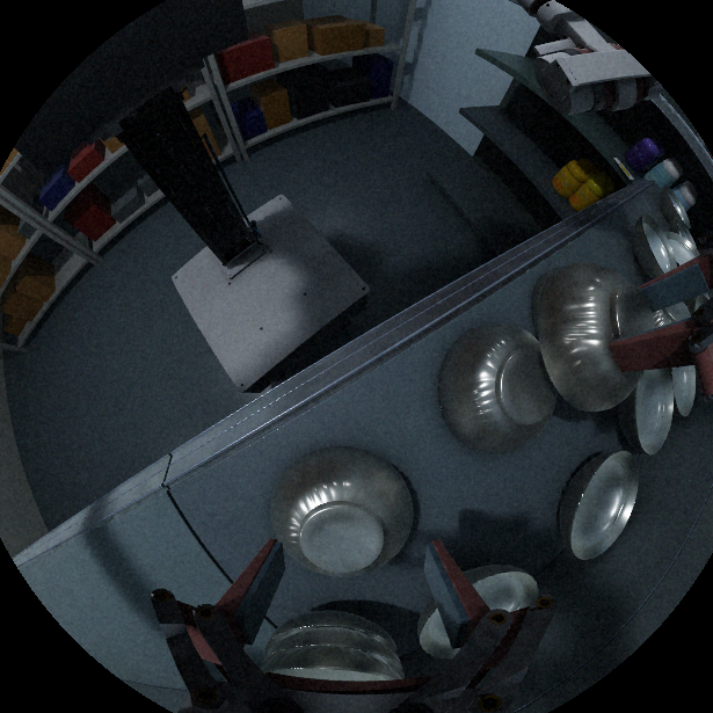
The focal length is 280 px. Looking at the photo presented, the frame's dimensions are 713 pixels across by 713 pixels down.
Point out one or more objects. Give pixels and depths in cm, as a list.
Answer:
- steel bowl (580, 370): 13.5 cm

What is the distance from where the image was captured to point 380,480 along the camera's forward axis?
183 millimetres

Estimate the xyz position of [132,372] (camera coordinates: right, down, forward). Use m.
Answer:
(-1.268, 0.094, 1.222)

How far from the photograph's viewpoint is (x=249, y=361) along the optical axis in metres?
0.871

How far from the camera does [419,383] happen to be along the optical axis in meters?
0.223

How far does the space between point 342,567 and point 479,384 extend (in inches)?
6.36

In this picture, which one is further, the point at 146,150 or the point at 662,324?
the point at 146,150

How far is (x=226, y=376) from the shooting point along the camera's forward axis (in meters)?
1.247

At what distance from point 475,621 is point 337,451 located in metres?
0.154

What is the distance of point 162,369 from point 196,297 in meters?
0.627

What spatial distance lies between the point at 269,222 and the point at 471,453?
1.036 metres

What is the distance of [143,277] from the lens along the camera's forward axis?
51.15 inches

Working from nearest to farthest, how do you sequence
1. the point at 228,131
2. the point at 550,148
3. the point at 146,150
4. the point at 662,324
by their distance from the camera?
the point at 662,324 < the point at 146,150 < the point at 550,148 < the point at 228,131

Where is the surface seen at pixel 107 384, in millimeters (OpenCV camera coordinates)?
(-1506, 170, 1202)

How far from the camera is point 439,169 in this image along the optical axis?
1358mm

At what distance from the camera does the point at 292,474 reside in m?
0.188

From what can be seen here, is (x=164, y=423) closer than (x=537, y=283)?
No

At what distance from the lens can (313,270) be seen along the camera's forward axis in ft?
3.023
